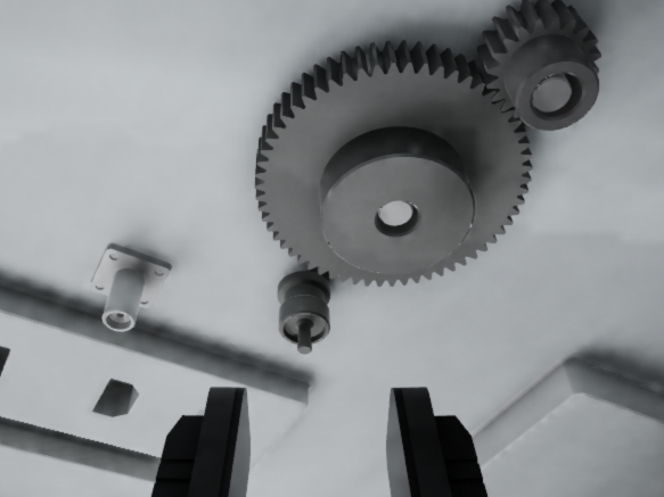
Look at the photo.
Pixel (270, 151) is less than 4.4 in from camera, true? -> no
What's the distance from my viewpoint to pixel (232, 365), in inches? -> Looks like 8.3 in.
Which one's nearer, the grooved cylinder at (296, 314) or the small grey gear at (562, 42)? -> Going with the small grey gear.
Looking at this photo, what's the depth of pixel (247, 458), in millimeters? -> Looks like 139 mm.
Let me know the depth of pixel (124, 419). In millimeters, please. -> Pixel (124, 419) sits about 217 mm away.
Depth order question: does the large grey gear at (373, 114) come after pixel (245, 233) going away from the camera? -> no
